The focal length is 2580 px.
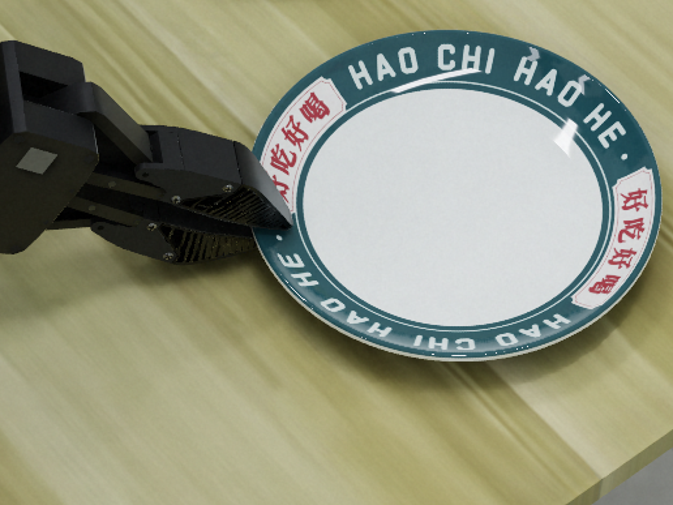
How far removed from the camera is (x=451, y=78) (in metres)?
1.29

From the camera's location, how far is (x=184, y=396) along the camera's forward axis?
119.0 centimetres

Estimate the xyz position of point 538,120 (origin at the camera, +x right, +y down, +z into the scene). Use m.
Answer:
(0.100, -0.065, 1.277)

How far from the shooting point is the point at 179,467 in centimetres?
116.7

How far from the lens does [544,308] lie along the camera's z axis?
1.21 metres

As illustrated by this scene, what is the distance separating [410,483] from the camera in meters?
1.16

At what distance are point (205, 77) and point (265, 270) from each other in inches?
4.97

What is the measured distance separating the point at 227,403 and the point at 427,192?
0.15 metres

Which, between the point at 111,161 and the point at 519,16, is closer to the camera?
the point at 111,161

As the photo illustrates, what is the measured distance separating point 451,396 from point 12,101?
0.811 feet

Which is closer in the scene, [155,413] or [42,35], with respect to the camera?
[155,413]

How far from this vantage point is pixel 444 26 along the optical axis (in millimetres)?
1333

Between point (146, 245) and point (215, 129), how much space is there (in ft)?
0.35

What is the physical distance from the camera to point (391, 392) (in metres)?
1.19

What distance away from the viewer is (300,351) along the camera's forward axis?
1207 millimetres

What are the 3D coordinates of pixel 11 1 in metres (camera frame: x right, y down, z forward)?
(-0.169, -0.130, 1.338)
